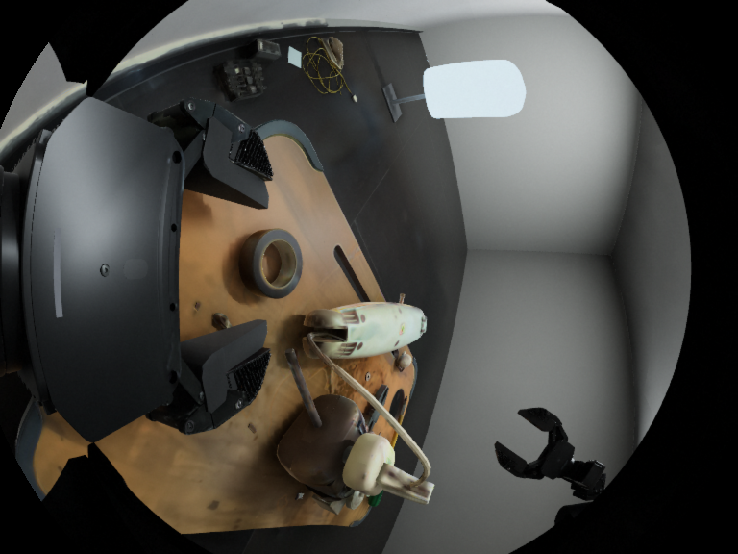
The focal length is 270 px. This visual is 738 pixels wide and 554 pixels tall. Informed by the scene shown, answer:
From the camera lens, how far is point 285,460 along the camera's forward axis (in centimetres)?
19.7

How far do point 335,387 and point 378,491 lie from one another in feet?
0.47

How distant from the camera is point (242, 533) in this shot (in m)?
0.40

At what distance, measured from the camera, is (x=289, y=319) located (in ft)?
0.81

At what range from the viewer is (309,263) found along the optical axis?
0.27m

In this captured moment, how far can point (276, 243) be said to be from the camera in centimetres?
22.2

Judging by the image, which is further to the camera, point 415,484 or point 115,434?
point 415,484

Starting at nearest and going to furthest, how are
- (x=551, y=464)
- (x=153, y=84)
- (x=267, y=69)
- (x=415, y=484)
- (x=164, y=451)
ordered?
(x=164, y=451)
(x=415, y=484)
(x=551, y=464)
(x=153, y=84)
(x=267, y=69)

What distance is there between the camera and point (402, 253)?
6.111 ft

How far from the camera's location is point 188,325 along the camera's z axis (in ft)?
0.51

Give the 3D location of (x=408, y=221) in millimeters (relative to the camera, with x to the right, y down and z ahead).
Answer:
(292, -404, 1960)

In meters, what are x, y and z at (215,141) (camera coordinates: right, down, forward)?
(-0.067, -0.059, 0.096)

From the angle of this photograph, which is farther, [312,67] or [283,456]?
[312,67]

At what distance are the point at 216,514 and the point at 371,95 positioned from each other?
178.5 centimetres

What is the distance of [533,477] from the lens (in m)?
0.37

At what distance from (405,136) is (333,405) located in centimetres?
202.4

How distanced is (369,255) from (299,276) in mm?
1225
